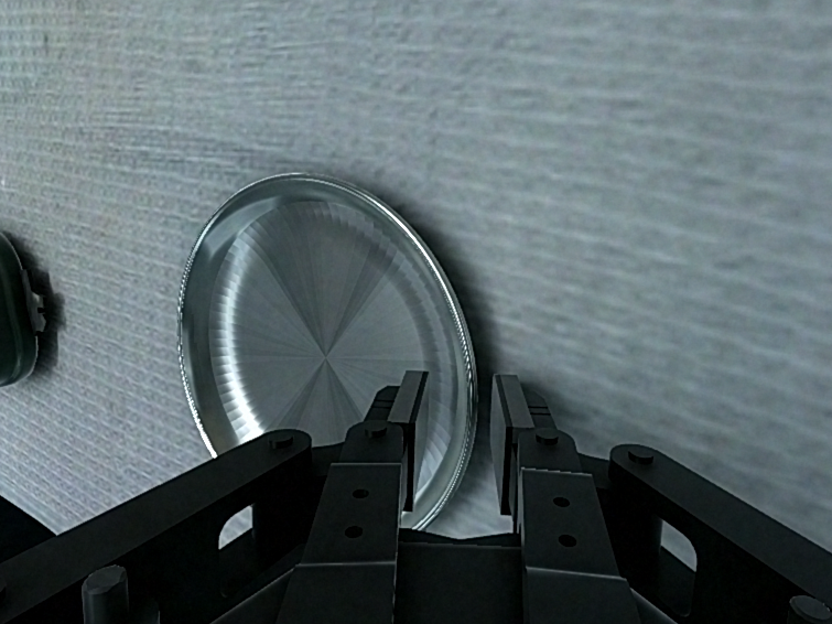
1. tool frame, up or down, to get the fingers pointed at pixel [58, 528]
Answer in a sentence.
To aim directly at pixel [58, 528], the end effector must shift, in its own frame, down.
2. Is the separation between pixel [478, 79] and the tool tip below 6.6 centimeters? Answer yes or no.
No.
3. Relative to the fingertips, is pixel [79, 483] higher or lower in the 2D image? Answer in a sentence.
Pixel [79, 483] is lower in the 2D image.
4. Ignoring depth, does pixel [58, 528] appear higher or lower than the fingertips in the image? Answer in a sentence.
Pixel [58, 528] is lower in the image.
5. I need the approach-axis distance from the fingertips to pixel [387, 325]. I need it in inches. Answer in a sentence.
The forward offset of pixel [387, 325] from the gripper's fingertips along the gripper's pointing direction is 1.4 inches.
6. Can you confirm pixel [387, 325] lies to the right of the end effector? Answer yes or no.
No.
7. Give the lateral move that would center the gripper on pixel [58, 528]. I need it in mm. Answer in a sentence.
I need to move sideways to line up with pixel [58, 528], and the move is 236 millimeters left.
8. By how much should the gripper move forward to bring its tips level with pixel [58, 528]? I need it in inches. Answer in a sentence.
The axial distance from the jaws to pixel [58, 528] is 5.4 inches.
